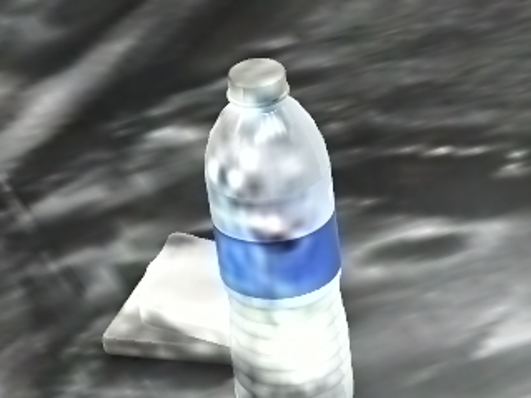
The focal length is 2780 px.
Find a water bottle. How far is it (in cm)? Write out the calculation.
Location: (308, 383)
Edges: (216, 255), (337, 238)
Apparent size = sqrt((337 - 216)**2 + (255 - 238)**2) = 122 px
Physical size ~ 6.2 cm
Depth = focal length * physical size / apparent size = 2780 * 6.2 / 122 = 141.3 cm
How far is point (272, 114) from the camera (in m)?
1.36
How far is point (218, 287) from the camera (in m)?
1.53
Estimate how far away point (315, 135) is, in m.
1.38
